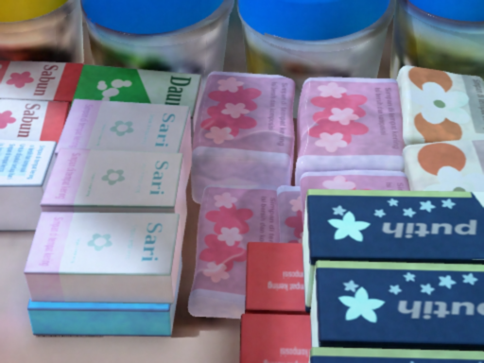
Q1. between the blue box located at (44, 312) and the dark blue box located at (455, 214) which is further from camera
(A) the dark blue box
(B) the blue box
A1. (B) the blue box

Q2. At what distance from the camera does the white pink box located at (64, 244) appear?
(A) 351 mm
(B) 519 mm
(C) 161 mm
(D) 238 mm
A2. (B) 519 mm

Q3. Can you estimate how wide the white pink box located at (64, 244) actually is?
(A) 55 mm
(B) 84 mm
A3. (A) 55 mm

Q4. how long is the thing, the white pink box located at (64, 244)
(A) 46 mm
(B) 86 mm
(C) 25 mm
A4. (B) 86 mm

